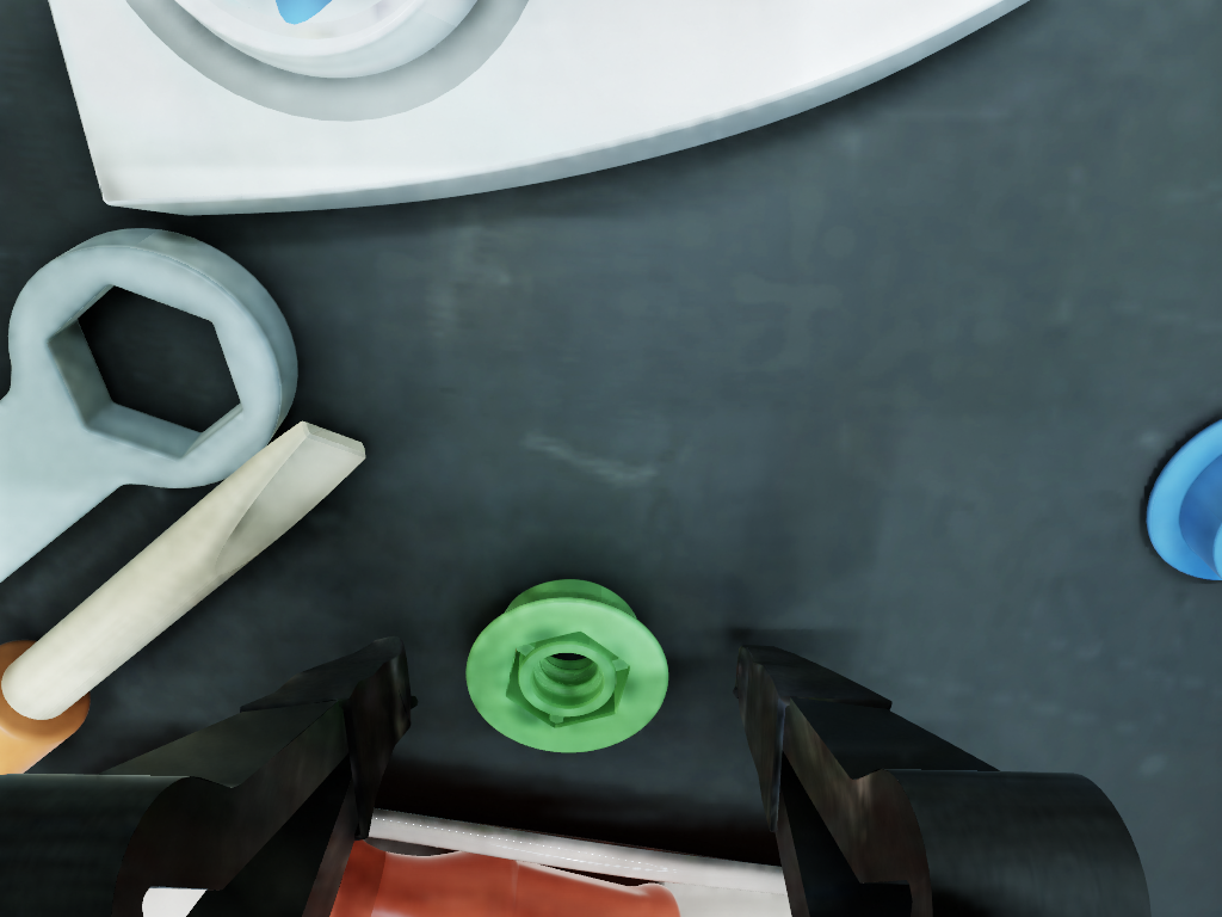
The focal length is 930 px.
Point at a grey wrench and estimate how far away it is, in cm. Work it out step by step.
Position in the image: (56, 387)
Opposite edges: (54, 259), (159, 486)
Apparent size = sqrt((159 - 54)^2 + (486 - 259)^2) = 250 px
Physical size: about 3.6 cm
Depth = focal length * physical size / apparent size = 930 * 3.6 / 250 = 13.4 cm
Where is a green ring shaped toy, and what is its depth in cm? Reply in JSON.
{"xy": [630, 659], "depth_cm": 15.4}
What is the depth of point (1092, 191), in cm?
13.0
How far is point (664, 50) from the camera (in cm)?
9.7
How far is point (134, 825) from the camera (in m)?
0.087
